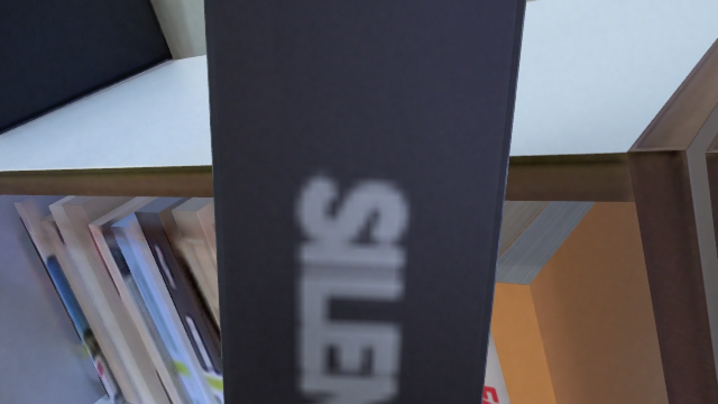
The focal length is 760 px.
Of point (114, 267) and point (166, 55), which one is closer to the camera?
point (114, 267)

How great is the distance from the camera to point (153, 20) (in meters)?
0.65

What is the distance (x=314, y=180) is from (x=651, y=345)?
393mm

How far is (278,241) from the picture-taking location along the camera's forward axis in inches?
2.80

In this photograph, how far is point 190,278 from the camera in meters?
0.55

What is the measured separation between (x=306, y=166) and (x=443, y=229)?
0.01m

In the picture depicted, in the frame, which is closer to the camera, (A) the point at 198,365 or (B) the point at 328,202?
(B) the point at 328,202

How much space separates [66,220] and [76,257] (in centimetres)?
3.8

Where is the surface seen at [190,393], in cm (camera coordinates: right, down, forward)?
(-14.3, 16.2, 64.2)

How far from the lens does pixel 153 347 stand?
0.63 meters

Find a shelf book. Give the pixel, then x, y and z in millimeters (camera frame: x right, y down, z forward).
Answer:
(90,205), at (-213, 3, 599)

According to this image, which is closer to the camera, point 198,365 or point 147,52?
point 198,365

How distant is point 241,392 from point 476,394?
2.4 cm

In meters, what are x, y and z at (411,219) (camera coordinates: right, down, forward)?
(0.005, 0.002, 0.070)

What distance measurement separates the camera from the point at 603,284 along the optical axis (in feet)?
1.19

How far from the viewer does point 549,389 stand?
1.065 feet

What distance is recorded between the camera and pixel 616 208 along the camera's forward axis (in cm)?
37.4

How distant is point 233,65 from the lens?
6.5cm
